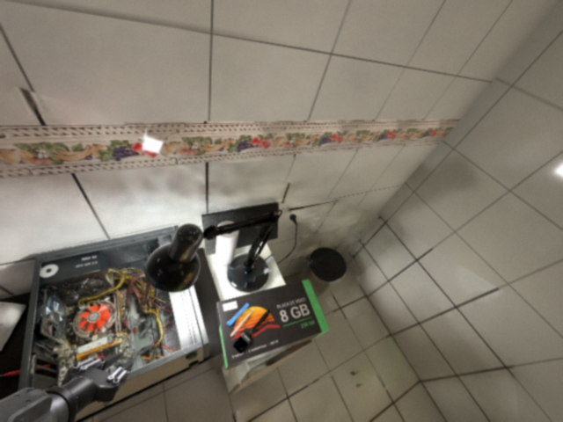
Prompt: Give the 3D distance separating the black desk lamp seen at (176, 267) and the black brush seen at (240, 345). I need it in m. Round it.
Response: 0.3 metres

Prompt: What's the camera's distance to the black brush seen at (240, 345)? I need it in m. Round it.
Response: 0.6 metres

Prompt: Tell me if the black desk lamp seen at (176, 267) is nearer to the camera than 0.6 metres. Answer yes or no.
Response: Yes

